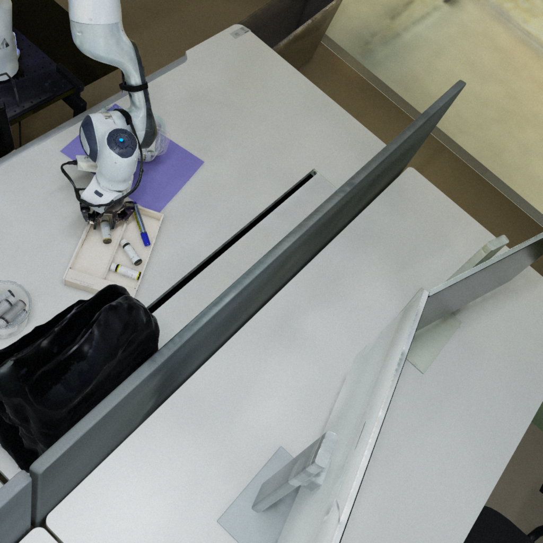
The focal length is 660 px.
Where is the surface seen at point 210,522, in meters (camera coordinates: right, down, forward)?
(-0.138, 0.565, 1.484)

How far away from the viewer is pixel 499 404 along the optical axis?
188.2 cm

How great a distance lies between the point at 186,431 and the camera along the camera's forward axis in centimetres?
157.1

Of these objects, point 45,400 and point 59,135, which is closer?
point 45,400

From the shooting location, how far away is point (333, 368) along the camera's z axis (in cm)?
177.9

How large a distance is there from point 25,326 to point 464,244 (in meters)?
1.369

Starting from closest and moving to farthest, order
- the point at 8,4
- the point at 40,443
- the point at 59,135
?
1. the point at 40,443
2. the point at 8,4
3. the point at 59,135

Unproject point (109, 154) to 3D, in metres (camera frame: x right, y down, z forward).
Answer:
(-0.361, -0.262, 1.468)

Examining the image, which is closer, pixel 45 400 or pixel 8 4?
pixel 45 400

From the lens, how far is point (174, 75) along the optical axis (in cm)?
214.5

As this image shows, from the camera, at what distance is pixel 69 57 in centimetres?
202.3

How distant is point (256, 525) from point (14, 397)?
66.7 centimetres

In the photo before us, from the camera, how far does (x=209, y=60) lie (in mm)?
2228

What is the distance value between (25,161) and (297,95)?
0.945 metres

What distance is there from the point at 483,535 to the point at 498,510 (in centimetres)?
65.7

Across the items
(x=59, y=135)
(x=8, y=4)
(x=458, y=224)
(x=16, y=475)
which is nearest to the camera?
(x=16, y=475)

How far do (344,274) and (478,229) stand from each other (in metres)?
0.566

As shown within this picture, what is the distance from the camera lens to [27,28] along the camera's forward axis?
2.030 meters

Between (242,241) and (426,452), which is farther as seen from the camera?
(242,241)

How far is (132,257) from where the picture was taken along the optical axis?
1735mm

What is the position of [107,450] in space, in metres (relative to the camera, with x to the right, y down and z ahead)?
(-0.361, 0.396, 1.455)

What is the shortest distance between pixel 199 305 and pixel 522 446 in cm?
166.6

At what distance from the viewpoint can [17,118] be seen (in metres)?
1.848
